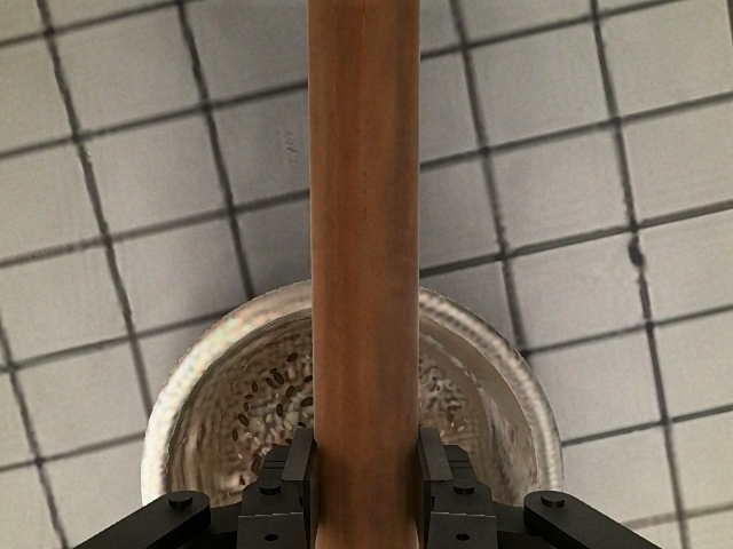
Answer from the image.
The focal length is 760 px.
lens-to-spot at <686, 94> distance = 10.9 inches
depth at the spot at <676, 388> = 11.6 inches
the spot at <667, 459> to the spot at <131, 196> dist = 9.1 inches
